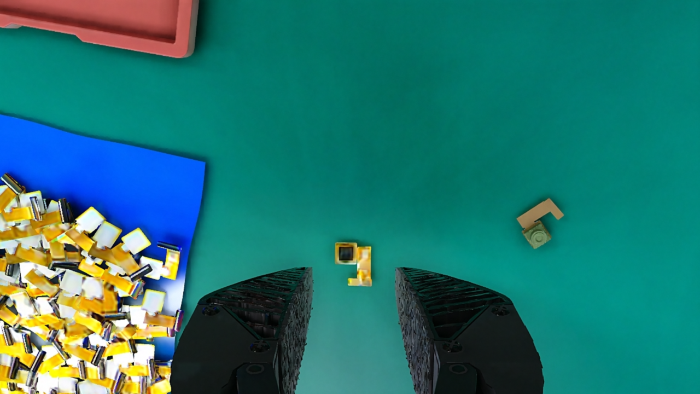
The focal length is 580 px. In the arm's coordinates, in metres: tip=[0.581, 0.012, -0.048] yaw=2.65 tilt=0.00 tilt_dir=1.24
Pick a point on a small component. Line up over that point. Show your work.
Small component: pixel (541, 235)
Spot straight below the gripper: (353, 260)
Gap right in the picture ≈ 0.071 m
Gap up in the picture ≈ 0.012 m
Picture right, in the arm's axes = (cos(yaw), sin(yaw)) = (cos(2.65), sin(2.65)) = (-0.882, 0.472)
Picture up, in the arm's axes = (-sin(yaw), cos(yaw)) = (-0.472, -0.882)
Move = gap right * picture right + gap up * picture up = 0.071 * (-0.882, 0.472) + 0.012 * (-0.472, -0.882) = (-0.068, 0.023) m
Target = tip + move = (0.581, 0.012) + (-0.068, 0.023) = (0.513, 0.035) m
Distance to move = sqrt((-0.068)^2 + 0.023^2) = 0.072 m
Lined up before the move (within 0.02 m)? 0.072 >= 0.02, so no
